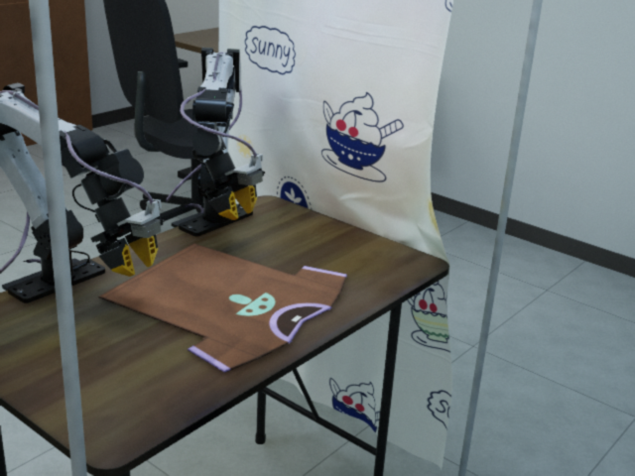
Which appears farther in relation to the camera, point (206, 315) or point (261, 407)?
point (261, 407)

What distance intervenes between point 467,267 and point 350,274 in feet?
5.982

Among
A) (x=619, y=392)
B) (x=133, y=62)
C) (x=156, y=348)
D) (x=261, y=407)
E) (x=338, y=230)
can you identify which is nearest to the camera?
(x=156, y=348)

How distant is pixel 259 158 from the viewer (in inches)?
71.02

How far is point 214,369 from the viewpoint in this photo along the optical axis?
1494 mm

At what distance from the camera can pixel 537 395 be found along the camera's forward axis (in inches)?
108.36

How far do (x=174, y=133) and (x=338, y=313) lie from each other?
2.022 metres

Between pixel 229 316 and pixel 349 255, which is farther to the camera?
pixel 349 255

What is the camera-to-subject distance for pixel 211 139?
5.738 ft

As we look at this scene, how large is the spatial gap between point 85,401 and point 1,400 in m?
0.139

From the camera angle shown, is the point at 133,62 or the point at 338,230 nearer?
the point at 338,230

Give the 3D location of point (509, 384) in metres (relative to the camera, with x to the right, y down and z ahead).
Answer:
(0.647, 0.493, 2.801)

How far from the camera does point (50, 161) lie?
2.964ft

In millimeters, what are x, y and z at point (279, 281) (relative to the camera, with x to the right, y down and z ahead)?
(-83, 93, 1801)

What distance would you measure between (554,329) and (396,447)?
3.230 ft

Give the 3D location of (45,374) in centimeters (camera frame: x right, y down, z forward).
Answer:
(-47.6, 23.8, 145.3)

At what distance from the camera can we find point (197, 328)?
5.271 feet

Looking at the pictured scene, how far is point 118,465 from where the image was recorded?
1.251 m

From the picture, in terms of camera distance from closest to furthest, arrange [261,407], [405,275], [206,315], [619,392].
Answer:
[206,315] < [405,275] < [261,407] < [619,392]

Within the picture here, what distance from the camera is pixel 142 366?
1490mm

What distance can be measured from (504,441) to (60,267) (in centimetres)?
188.0

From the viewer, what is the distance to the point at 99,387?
142.7 centimetres

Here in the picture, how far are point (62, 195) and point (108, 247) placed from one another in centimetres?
65.0
